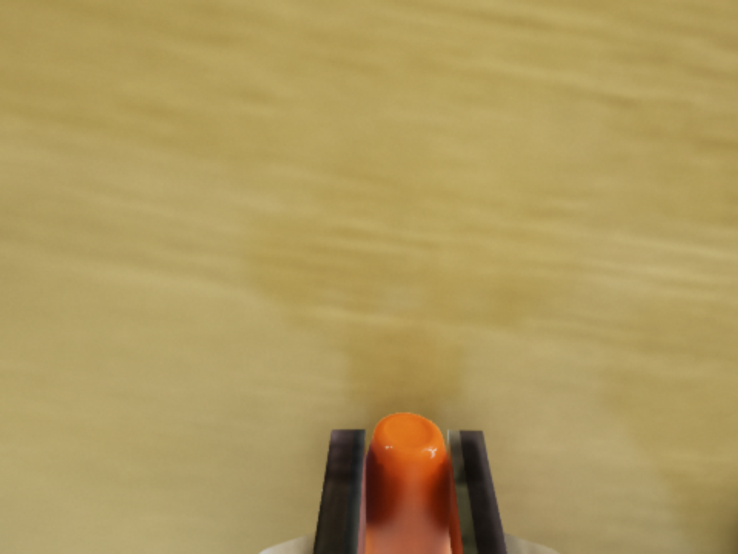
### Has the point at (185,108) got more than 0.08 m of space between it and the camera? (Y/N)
Y

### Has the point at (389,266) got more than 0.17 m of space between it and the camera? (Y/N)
N

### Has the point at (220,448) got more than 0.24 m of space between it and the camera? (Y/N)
N

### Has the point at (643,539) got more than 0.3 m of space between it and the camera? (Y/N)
N

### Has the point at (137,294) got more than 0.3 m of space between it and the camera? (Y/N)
N

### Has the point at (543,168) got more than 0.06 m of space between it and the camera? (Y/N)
Y

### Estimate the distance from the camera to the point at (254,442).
Approximately 0.143 m

